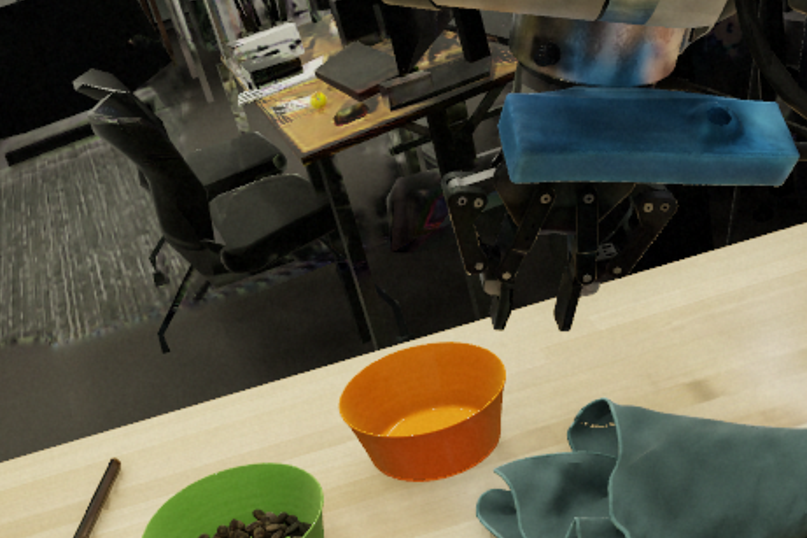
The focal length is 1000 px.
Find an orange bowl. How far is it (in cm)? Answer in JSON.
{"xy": [431, 435], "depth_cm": 65.4}
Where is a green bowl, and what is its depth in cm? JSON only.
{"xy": [261, 489], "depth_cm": 68.2}
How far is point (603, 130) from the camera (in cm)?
47.3
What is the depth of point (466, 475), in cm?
68.5
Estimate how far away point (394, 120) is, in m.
2.284
